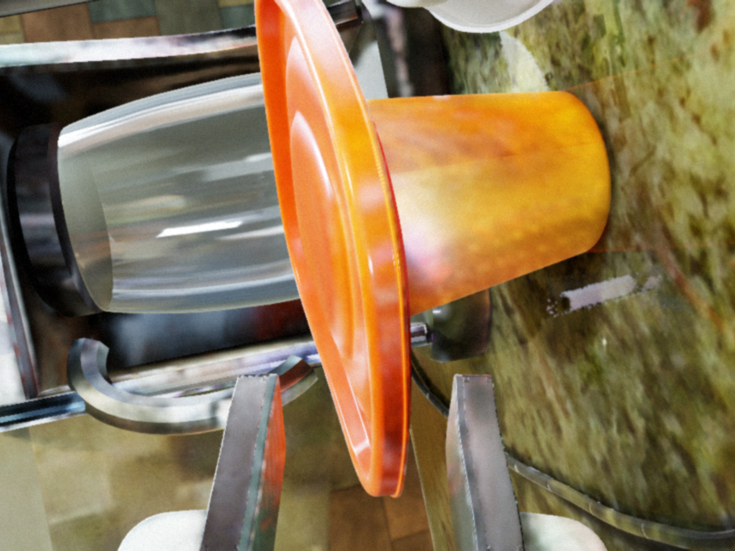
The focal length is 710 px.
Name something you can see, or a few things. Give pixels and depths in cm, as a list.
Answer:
- lunchbox lid (358, 362): 22.3 cm

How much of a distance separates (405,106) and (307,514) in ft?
1.420

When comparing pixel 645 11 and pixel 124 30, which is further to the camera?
pixel 124 30

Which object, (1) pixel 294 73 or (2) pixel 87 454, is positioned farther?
(2) pixel 87 454

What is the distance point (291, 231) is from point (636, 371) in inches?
6.24

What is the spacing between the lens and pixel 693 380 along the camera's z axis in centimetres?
20.2

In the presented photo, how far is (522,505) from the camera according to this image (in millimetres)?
360

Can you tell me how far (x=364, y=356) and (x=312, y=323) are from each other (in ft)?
0.331

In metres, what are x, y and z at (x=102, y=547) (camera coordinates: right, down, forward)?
(-0.202, 0.207, 0.538)

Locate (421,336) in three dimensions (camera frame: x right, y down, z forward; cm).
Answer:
(2.6, 2.9, 34.0)

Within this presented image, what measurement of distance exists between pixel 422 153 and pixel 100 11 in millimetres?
458

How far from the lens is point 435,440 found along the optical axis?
511 millimetres

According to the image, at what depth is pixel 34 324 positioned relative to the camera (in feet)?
1.137

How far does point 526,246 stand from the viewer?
219mm

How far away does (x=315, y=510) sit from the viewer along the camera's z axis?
56.9 cm

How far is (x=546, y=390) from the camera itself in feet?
0.993

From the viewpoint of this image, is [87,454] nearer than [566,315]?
No

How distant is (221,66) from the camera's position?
1.235 ft
